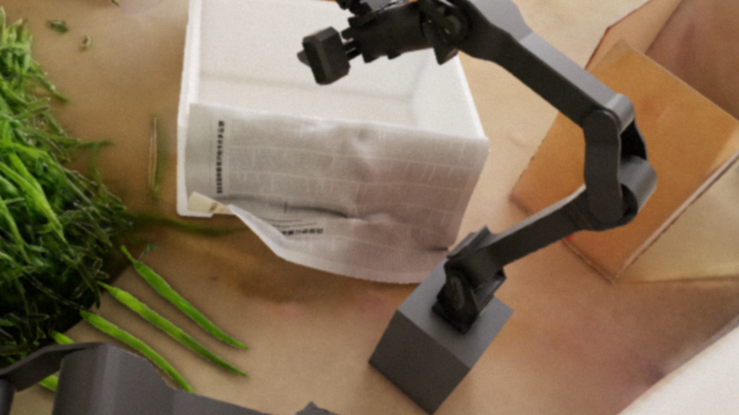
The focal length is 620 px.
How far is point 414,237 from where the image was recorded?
1225 mm

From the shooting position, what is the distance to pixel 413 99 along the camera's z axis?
4.976 feet

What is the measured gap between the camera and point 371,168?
1063 millimetres

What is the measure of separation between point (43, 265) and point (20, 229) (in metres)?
0.066

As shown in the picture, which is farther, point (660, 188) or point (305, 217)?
point (660, 188)

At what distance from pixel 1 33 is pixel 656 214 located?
1420 mm

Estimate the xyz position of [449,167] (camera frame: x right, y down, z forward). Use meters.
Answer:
(0.148, -0.073, 1.140)

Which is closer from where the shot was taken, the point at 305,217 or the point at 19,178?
the point at 19,178

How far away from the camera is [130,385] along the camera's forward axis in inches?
19.51

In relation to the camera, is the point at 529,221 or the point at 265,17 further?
the point at 265,17

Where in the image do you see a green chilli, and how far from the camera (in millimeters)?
(149,272), 1067 millimeters

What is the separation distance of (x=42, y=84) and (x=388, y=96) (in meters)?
0.768

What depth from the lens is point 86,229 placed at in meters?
1.034

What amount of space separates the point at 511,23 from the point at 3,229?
79.3cm

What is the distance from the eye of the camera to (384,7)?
76.0 cm

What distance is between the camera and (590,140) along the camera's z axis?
2.117 ft

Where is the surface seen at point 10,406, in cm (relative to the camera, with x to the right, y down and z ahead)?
(-28.8, 16.0, 48.7)

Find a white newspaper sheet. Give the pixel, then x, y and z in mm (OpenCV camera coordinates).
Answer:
[362,197], at (-12, -17, 1088)

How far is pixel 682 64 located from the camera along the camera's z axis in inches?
61.25
